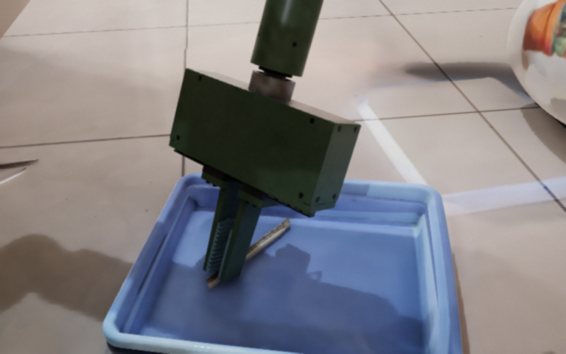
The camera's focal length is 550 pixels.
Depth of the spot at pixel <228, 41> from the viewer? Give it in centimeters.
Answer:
98.6cm
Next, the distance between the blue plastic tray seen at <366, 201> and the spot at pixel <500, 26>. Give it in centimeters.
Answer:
67.0cm
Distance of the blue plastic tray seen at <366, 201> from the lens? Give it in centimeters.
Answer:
54.1cm
